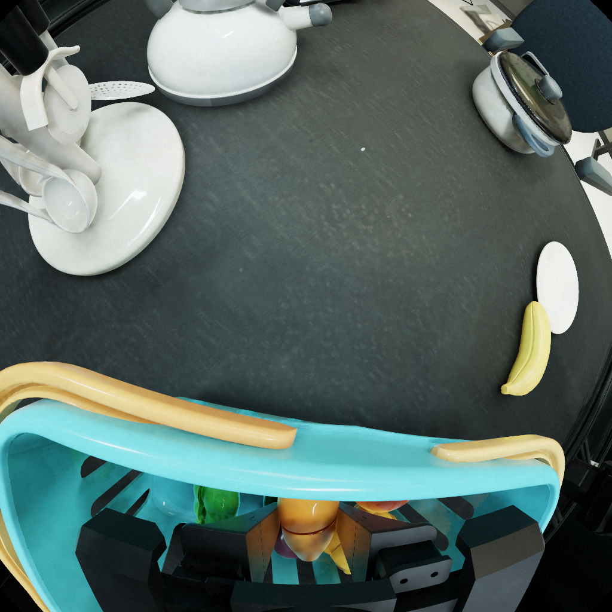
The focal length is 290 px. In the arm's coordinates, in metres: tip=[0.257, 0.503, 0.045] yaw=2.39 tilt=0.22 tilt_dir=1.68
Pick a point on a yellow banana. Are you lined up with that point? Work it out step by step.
Yellow banana: at (536, 314)
Where the gripper would land: (308, 503)
Offset right in the image: about 0.211 m
Offset up in the image: about 0.119 m
Image right, in the arm's axes = (cos(yaw), sin(yaw)) = (cos(2.39), sin(2.39)) = (-0.731, 0.683)
Image up, in the arm's axes = (-sin(yaw), cos(yaw)) = (-0.683, -0.731)
Move = offset right * image right + offset up * image up = 0.211 * (-0.731, 0.683) + 0.119 * (-0.683, -0.731) = (-0.236, 0.057) m
Goal = tip + move = (0.257, 0.503) + (-0.236, 0.057) = (0.021, 0.560) m
Distance to move = sqrt((-0.236)^2 + 0.057^2) = 0.243 m
Lined up (within 0.02 m)? 0.243 >= 0.02, so no
